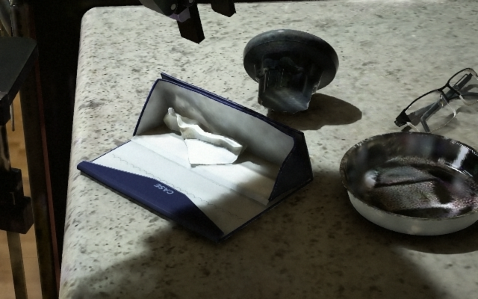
- Jaw opening for the black lid at [304, 62] in cm? Answer in JSON.
- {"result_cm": 7.8}
